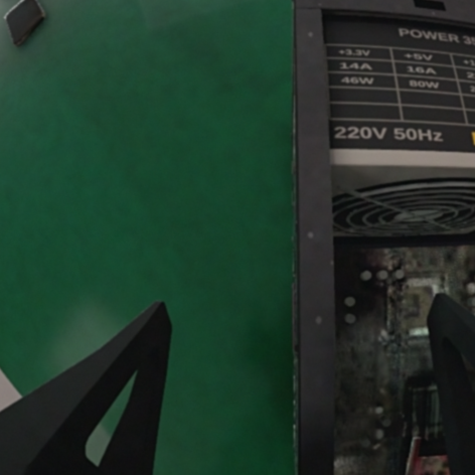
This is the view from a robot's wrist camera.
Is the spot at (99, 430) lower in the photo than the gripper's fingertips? Yes.
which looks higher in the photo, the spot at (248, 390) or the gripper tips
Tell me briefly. In the photo, the gripper tips appear higher than the spot at (248, 390).
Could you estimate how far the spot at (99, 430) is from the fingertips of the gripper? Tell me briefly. The gap from the gripper tips to the spot at (99, 430) is around 0.268 m.
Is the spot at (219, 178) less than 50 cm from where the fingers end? yes
